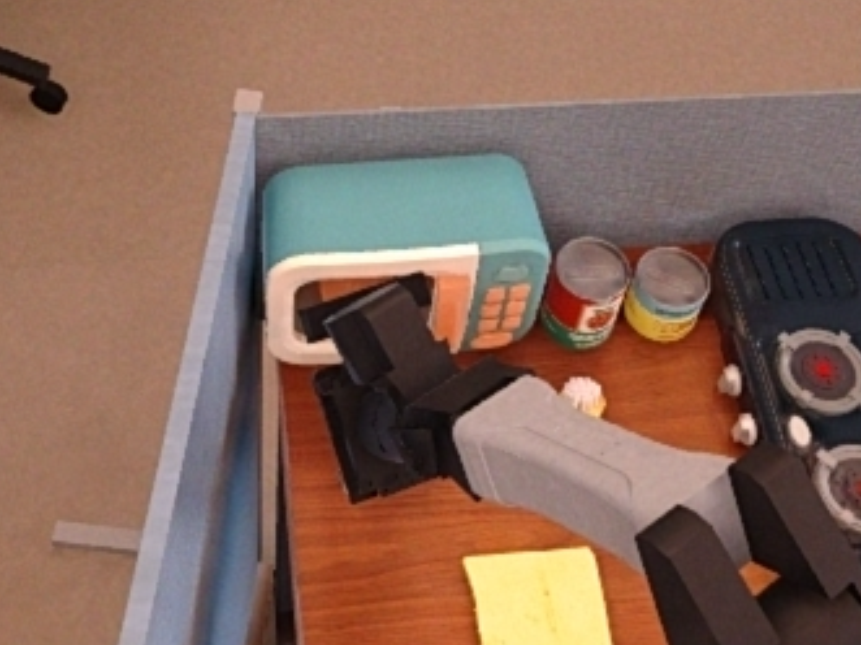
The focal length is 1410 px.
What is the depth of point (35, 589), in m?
1.800
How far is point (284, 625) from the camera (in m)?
1.754
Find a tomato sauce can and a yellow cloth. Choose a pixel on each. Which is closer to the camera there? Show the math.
Tomato sauce can: pixel (570, 310), depth: about 120.9 cm
Yellow cloth: pixel (521, 625), depth: about 108.2 cm
Depths: 108.2 < 120.9
Closer to the camera: yellow cloth
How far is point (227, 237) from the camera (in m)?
1.050
